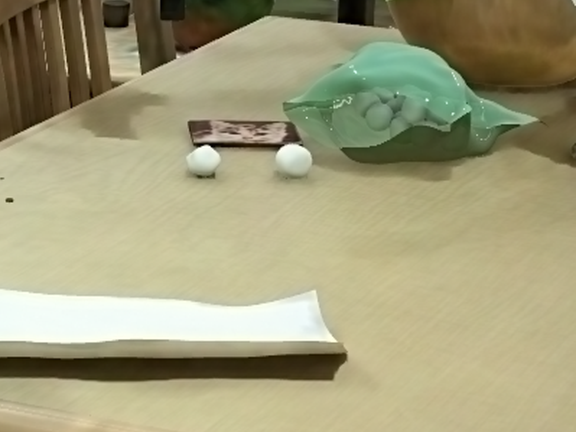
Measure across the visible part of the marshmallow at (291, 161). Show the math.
Physical size ≈ 3.2 cm
Edge pixels: (275, 161), (311, 161)
Apparent size = 311 - 275 = 36 px
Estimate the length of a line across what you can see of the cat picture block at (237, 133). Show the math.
Physical size ≈ 9.8 cm
Edge pixels: (190, 133), (298, 133)
Apparent size = 298 - 190 = 108 px
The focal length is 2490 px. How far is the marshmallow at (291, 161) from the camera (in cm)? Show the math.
Distance = focal length · physical size / apparent size = 2490 · 3.2 / 36 = 221.3 cm
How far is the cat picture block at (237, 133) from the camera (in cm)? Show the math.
Distance = focal length · physical size / apparent size = 2490 · 9.8 / 108 = 225.9 cm
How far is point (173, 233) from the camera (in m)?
1.97
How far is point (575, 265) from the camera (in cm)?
191.3
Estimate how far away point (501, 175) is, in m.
2.17
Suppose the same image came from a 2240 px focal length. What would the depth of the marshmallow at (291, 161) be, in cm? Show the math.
Distance = focal length · physical size / apparent size = 2240 · 3.2 / 36 = 199.1 cm
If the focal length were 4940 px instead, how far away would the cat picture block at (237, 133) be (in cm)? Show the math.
Distance = focal length · physical size / apparent size = 4940 · 9.8 / 108 = 448.3 cm
